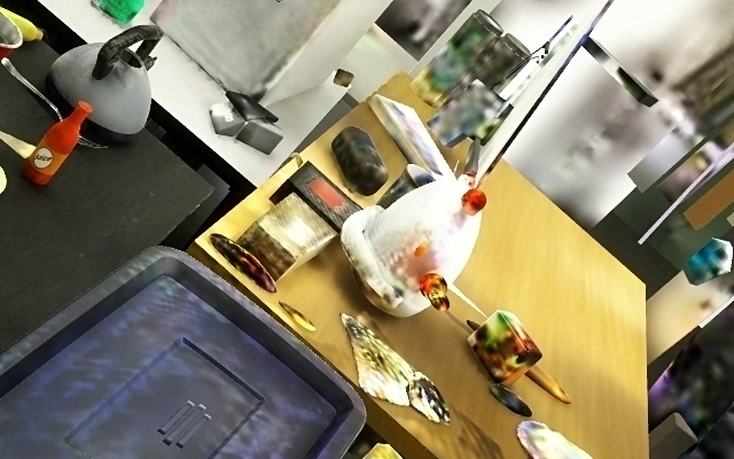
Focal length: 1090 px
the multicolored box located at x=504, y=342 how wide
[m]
0.08 m.
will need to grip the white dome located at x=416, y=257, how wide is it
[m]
0.18 m.
